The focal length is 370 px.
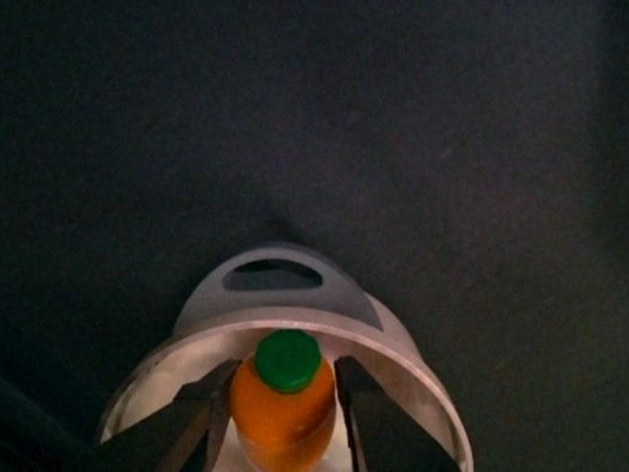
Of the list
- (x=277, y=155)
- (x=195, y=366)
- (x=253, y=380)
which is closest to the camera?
(x=253, y=380)

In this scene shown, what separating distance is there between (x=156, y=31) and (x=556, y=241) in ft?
0.571

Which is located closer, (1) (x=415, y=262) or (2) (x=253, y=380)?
(2) (x=253, y=380)

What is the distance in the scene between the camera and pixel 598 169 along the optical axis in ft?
0.459

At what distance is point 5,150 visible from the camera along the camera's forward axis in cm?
15.2

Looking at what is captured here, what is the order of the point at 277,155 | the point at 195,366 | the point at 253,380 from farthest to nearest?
the point at 195,366 > the point at 277,155 > the point at 253,380

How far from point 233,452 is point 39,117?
0.536 ft

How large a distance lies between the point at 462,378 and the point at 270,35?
6.47 inches

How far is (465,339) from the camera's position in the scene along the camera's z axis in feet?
0.533

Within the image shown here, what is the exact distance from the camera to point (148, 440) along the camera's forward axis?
96mm

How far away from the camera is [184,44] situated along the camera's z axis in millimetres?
137

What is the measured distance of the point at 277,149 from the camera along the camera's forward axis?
14.5cm

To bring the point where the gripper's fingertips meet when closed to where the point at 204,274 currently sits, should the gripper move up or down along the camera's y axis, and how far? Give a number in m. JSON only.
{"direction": "up", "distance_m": 0.033}

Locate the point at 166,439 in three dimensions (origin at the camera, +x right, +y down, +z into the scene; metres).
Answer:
(-0.037, 0.051, 0.096)

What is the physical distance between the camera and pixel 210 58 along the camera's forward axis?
0.138m

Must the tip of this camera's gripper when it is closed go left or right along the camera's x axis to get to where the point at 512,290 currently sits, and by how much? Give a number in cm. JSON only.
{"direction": "right", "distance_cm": 9.5}

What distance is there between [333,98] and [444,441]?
12.9 cm

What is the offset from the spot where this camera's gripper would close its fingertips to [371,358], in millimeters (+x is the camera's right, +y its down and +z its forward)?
(35, 5, 19)

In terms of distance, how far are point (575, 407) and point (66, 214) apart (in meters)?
0.241

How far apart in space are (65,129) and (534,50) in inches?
6.98

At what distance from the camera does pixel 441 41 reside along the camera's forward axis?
131 millimetres

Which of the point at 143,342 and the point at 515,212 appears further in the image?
the point at 143,342

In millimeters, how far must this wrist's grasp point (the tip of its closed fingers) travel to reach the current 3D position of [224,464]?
69

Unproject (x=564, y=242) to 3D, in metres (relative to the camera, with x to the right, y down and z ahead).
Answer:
(0.104, 0.003, 0.148)

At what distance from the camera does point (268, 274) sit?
0.396 ft

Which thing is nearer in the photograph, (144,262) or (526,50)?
(526,50)

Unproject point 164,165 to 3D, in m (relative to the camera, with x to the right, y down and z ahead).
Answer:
(-0.058, -0.028, 0.150)
